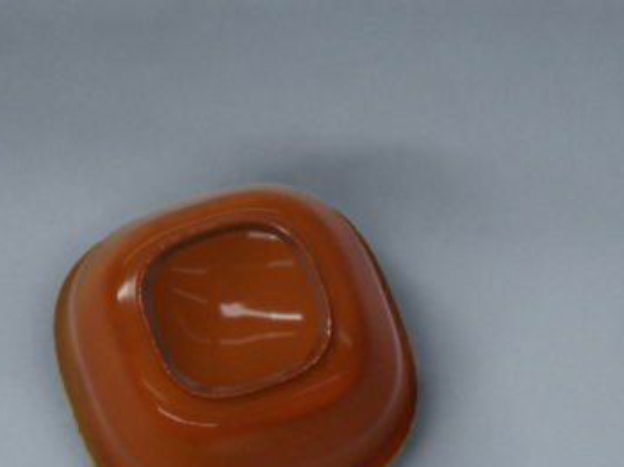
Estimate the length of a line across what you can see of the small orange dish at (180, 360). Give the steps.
True size ≈ 9.5 cm
Opposite edges: (73, 410), (395, 302)
Size in the image = √((395 − 73)² + (410 − 302)²) = 340 px
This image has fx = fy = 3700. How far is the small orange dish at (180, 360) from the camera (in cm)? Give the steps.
Depth = focal length × true size / size in the image = 3700 × 9.5 / 340 = 103.4 cm
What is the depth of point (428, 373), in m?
1.052
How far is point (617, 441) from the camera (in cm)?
104.7
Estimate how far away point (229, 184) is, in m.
1.068
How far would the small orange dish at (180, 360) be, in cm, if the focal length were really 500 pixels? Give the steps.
Depth = focal length × true size / size in the image = 500 × 9.5 / 340 = 14.0 cm
